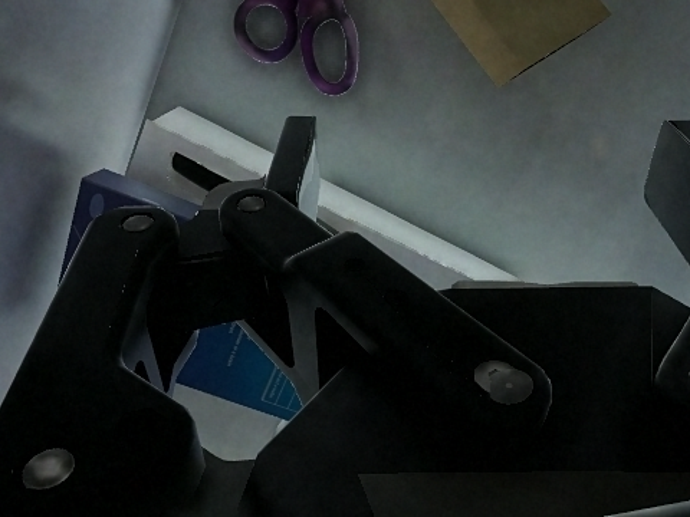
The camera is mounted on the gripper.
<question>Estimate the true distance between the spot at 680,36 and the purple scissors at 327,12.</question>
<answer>168 mm</answer>
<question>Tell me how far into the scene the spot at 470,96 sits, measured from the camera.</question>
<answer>314 mm</answer>
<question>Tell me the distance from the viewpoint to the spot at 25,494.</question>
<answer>68 mm</answer>
